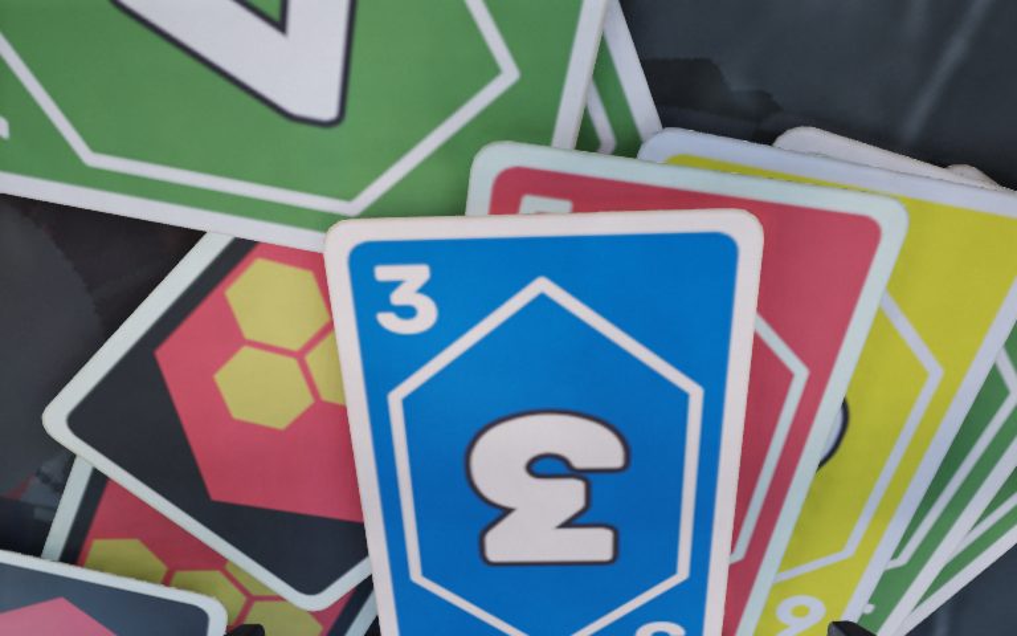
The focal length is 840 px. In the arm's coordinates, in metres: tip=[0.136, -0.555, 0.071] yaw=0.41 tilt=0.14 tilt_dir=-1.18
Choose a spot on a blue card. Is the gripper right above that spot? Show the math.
Blue card: pixel (497, 374)
Where the gripper would land: (542, 542)
Offset right in the image: about -0.006 m
Offset up in the image: about 0.030 m
Image right, in the arm's axes = (cos(yaw), sin(yaw)) = (cos(0.41), sin(0.41)) = (0.917, 0.399)
Image up, in the arm's axes = (-sin(yaw), cos(yaw)) = (-0.399, 0.917)
Move = offset right * image right + offset up * image up = -0.006 * (0.917, 0.399) + 0.030 * (-0.399, 0.917) = (-0.017, 0.025) m
New position = tip + move = (0.136, -0.555) + (-0.017, 0.025) = (0.119, -0.530) m
Length of the move = sqrt((-0.017)^2 + 0.025^2) = 0.030 m
Lined up (within 0.02 m)? 0.030 >= 0.02, so no
